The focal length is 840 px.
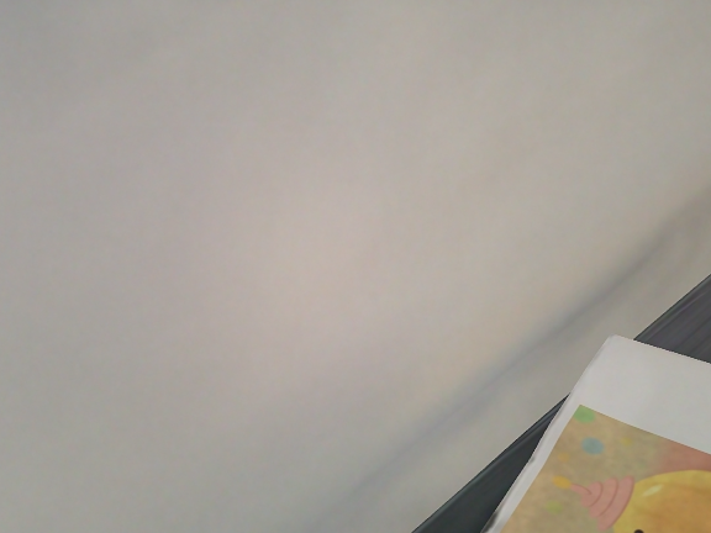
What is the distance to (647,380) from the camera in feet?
1.61

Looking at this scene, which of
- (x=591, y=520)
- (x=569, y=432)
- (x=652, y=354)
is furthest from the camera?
(x=652, y=354)

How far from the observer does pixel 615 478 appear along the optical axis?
0.45m

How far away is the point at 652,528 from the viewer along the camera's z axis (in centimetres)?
42.0

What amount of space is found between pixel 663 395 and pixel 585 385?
4.2cm

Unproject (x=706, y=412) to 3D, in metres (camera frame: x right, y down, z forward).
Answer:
(0.191, 0.080, 0.467)

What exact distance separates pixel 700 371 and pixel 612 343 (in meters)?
0.05

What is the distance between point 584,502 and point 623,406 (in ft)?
0.22

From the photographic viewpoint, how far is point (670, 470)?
17.44 inches

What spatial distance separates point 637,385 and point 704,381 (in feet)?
0.12

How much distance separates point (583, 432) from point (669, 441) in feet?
0.14

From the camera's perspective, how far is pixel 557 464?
0.46m

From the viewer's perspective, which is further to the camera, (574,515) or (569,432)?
(569,432)

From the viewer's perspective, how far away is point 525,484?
0.45m

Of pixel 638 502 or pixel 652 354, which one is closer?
pixel 638 502

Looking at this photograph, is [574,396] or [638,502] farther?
[574,396]

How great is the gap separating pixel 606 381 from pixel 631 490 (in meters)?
0.07

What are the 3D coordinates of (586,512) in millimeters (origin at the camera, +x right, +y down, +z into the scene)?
(118, 126, 434)

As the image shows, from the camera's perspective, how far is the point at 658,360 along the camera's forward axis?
50.0 cm

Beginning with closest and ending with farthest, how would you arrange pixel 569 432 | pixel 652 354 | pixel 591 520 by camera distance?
pixel 591 520 < pixel 569 432 < pixel 652 354

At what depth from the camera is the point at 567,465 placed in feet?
1.50

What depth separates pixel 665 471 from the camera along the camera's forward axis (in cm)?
44.3

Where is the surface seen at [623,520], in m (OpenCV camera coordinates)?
(0.134, 0.127, 0.427)
